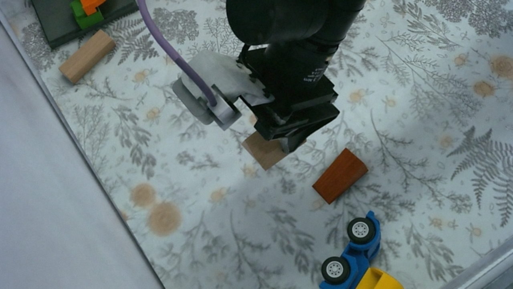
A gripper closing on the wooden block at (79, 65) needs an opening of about 29 millimetres.
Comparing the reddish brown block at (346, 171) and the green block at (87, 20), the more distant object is the green block.
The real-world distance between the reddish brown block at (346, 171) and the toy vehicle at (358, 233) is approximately 92 millimetres.
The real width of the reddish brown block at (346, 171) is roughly 33 millimetres.
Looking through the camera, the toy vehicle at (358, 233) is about 670 millimetres away.
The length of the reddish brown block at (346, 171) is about 60 millimetres.
